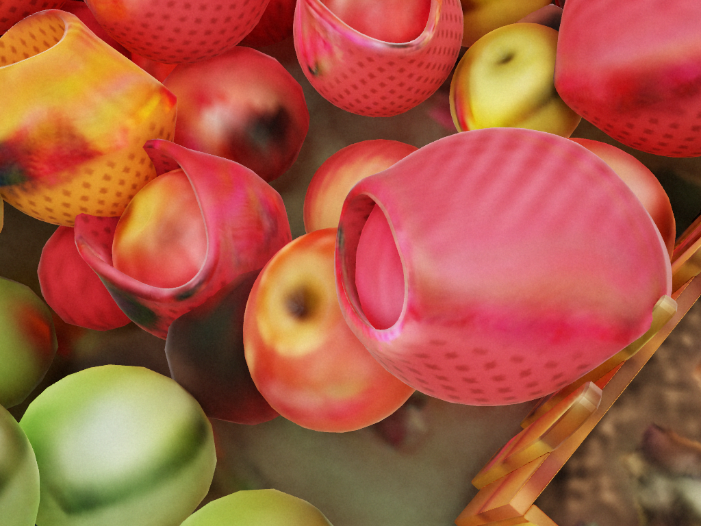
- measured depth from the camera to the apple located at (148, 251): 28.6 cm.
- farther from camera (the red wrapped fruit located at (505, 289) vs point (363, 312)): Point (363, 312).
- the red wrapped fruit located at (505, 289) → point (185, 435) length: 13.6 cm.
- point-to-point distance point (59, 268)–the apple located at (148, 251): 6.5 cm.
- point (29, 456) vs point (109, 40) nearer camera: Point (29, 456).
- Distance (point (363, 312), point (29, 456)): 11.1 cm.
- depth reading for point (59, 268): 32.6 cm.
